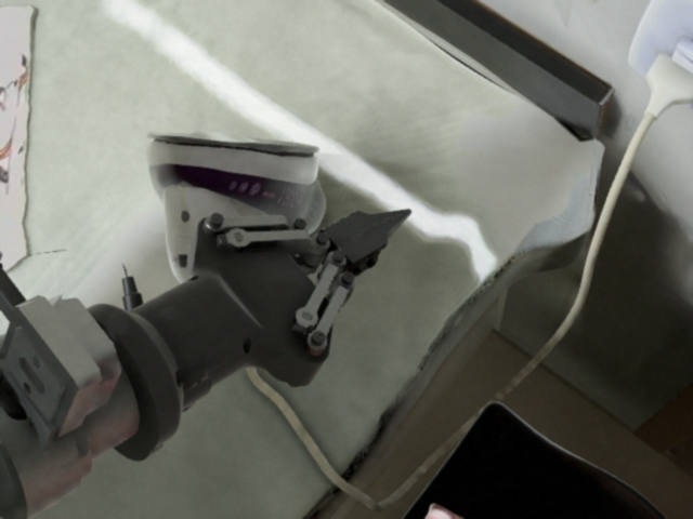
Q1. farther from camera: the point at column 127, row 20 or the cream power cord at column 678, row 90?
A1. The point at column 127, row 20 is more distant.

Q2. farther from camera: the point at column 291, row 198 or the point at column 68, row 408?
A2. The point at column 291, row 198 is more distant.

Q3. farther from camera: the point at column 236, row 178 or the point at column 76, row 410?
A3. The point at column 236, row 178 is more distant.

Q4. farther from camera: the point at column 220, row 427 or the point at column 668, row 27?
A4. The point at column 220, row 427 is more distant.

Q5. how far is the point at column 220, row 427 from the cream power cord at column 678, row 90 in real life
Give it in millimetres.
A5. 413 millimetres or so.

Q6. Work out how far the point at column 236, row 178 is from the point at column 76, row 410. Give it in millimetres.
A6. Approximately 298 millimetres.

